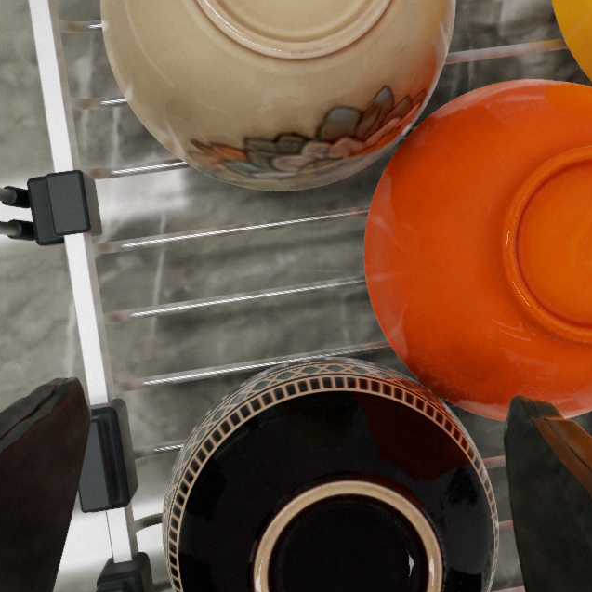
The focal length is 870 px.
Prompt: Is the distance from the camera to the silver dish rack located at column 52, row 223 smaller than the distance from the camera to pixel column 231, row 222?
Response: Yes

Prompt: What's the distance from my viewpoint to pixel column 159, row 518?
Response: Approximately 294 mm

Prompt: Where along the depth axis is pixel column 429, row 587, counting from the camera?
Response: Approximately 238 mm

